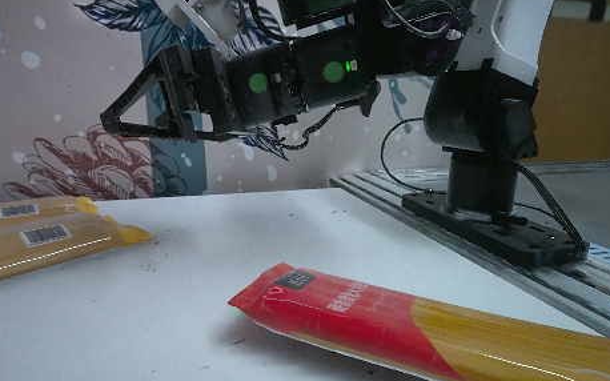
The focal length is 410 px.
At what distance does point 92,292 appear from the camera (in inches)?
11.71

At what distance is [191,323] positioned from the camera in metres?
0.263

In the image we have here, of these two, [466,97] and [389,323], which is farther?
[466,97]

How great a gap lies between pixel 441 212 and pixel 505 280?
0.111m

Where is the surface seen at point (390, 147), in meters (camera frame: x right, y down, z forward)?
(0.155, -0.078, 0.770)

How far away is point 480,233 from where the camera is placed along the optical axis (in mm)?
401

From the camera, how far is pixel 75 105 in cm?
57.8

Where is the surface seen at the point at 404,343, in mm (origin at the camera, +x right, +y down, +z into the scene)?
(49, 76, 204)

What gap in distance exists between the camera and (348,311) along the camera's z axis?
0.745ft

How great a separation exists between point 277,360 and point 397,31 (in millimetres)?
245

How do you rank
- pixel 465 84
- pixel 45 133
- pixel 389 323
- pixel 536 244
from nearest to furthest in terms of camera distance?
1. pixel 389 323
2. pixel 536 244
3. pixel 465 84
4. pixel 45 133

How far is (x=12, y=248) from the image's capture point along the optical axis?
32.0 cm

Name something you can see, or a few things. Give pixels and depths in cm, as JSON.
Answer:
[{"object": "red pasta bag", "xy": [598, 380], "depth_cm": 18.2}]

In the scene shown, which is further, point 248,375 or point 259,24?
point 259,24

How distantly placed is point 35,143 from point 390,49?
0.528m

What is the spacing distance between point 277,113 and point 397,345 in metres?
0.204

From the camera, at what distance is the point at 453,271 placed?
0.363 m

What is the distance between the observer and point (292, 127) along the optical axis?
694mm
